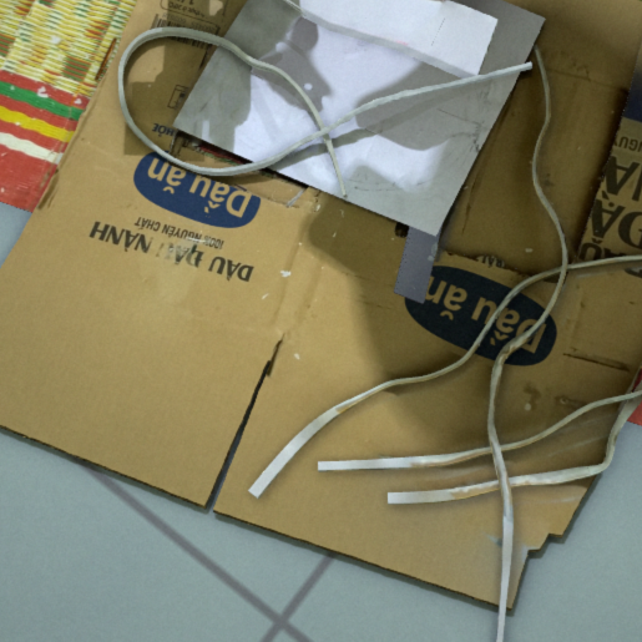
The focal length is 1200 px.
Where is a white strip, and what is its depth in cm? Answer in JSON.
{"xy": [451, 458], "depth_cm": 101.4}
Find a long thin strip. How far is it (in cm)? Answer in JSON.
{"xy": [137, 132], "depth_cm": 111.1}
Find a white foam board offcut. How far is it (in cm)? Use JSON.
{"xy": [392, 20], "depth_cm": 114.7}
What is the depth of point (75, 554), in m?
1.018
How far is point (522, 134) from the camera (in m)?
1.117
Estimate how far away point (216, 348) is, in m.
1.058
